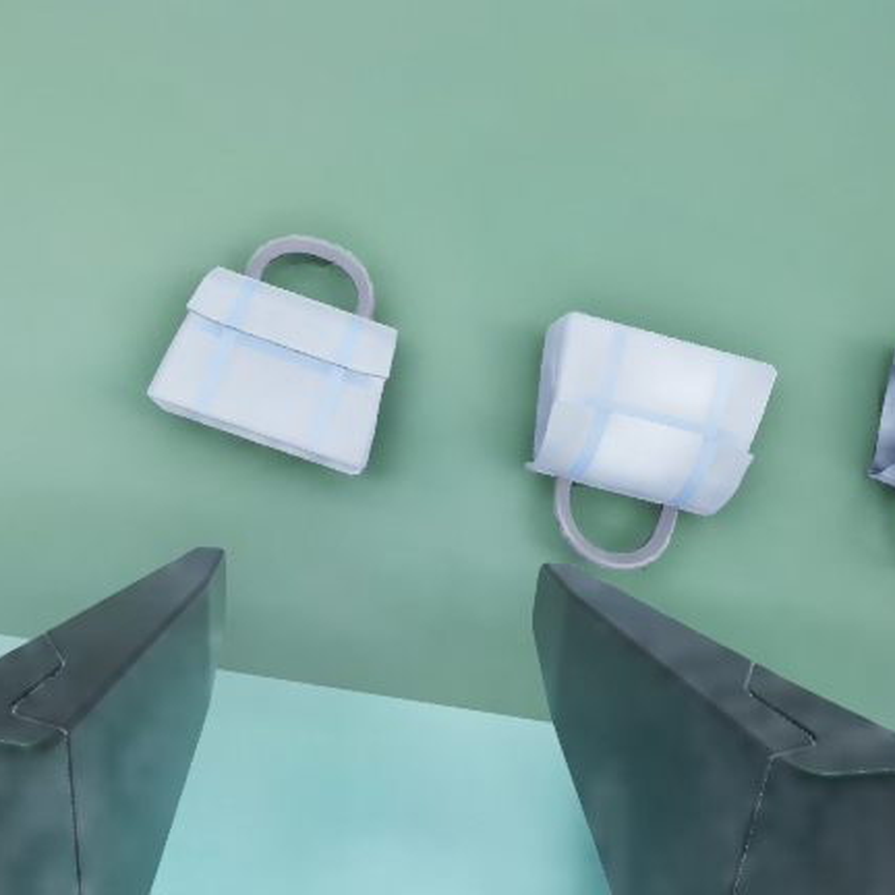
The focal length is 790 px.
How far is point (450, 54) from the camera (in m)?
0.19
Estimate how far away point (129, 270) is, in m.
0.18
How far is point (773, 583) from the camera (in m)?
0.18
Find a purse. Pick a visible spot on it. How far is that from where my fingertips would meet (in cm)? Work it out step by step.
Where the fingertips would meet: pixel (381, 591), depth ≈ 11.3 cm
Purse: pixel (624, 427), depth ≈ 16.2 cm
Forward = object depth - fingertip depth = 16.2 - 11.3 = 4.9 cm
Right of the fingertips ≈ 5.2 cm
Down from the fingertips ≈ -2.4 cm
Distance = √(forward² + right² + down²) = √(4.9² + 5.2² + (-2.4)²) = 7.5 cm
